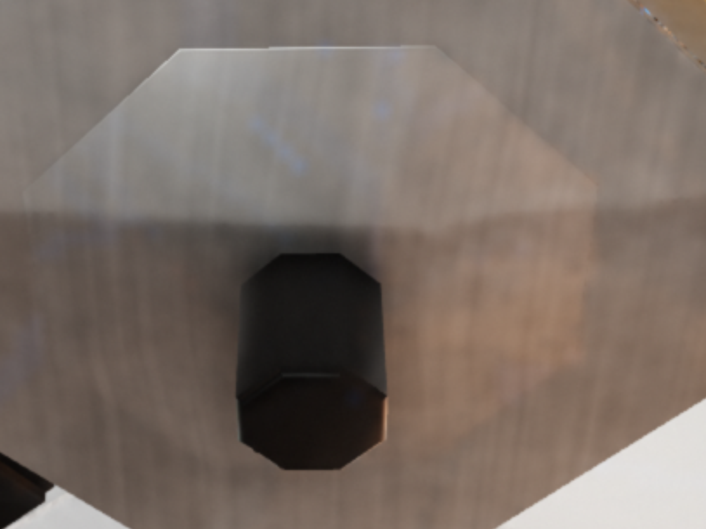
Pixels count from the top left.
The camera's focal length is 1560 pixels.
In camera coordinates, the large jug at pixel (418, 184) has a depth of 5.1 inches.
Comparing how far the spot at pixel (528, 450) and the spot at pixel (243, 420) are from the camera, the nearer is the spot at pixel (243, 420).
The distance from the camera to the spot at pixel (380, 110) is 4.9 inches.
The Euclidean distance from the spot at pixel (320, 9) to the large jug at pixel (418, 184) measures 0.7 inches.
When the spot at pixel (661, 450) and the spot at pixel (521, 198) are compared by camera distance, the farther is the spot at pixel (661, 450).
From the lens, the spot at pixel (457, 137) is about 5.0 inches away.
